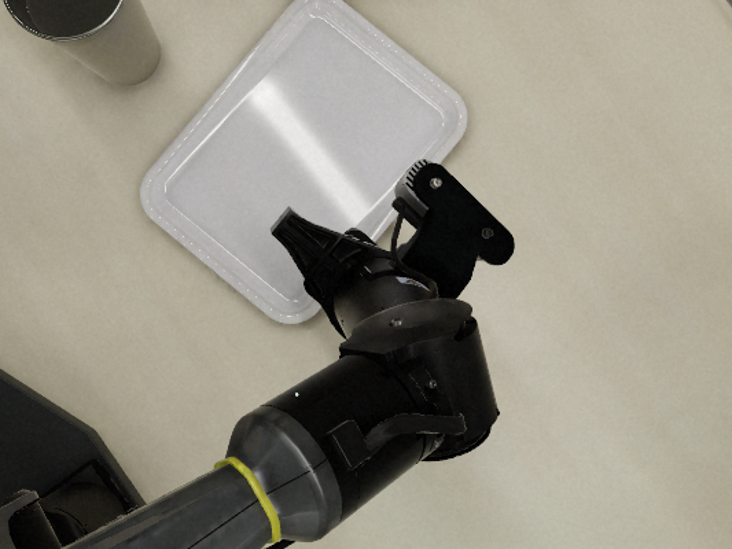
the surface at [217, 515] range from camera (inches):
10
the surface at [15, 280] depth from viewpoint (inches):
25
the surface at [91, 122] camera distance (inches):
26
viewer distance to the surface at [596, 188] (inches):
26
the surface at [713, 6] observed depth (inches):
27
